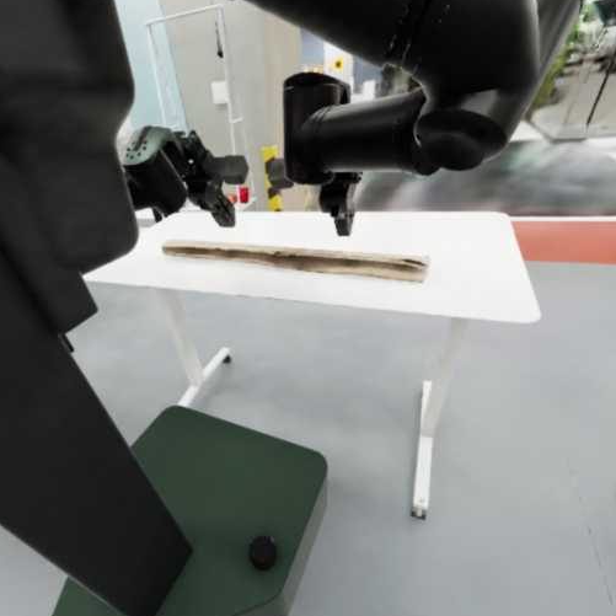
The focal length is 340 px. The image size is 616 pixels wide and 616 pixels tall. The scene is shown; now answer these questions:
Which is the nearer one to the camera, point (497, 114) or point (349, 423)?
point (497, 114)

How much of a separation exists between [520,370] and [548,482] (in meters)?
0.595

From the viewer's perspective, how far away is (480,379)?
166.1 centimetres

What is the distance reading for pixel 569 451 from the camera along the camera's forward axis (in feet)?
4.327

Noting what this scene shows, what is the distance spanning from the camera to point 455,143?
1.089ft

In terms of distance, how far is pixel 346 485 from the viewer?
3.914ft

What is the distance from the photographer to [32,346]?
34.5 cm

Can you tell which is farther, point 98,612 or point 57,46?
point 98,612

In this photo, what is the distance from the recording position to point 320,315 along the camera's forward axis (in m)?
2.200

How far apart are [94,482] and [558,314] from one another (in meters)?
2.355

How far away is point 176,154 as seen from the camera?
0.677 m

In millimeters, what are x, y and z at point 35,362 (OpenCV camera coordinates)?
(-318, 64, 348)

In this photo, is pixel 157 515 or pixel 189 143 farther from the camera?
pixel 189 143

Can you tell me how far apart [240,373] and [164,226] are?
816 millimetres

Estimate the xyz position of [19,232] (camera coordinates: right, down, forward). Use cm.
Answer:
(-28.7, -7.1, 31.4)

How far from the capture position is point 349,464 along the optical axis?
4.165ft

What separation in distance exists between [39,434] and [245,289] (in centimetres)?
54.9
